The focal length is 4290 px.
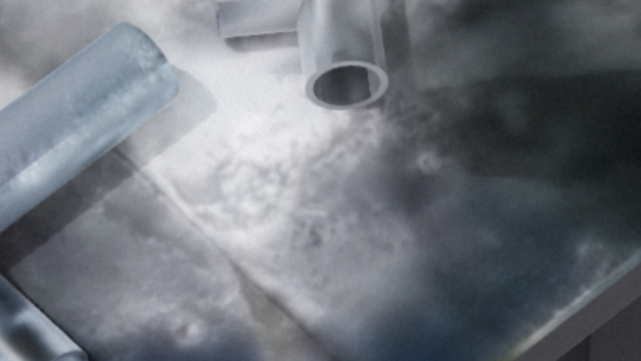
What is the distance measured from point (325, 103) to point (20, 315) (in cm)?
14.1

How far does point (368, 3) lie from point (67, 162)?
0.117m

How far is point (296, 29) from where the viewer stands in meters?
1.455

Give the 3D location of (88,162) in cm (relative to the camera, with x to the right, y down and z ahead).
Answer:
(-7.7, -0.6, 141.8)

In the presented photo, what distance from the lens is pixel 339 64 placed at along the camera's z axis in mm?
1423

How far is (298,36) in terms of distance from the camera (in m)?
1.443

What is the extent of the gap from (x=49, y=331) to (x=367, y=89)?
15.1cm

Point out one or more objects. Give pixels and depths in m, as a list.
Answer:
- grey pipe elbow (340, 50): 1.425 m

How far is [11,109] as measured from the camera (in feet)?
4.629

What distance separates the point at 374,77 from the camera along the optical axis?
4.731ft

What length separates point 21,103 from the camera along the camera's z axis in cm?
141.2

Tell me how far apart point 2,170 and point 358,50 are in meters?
0.126

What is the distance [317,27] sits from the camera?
1.433 metres

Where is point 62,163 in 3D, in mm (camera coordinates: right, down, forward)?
(-85, -5, 1408)

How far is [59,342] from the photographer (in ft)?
4.462
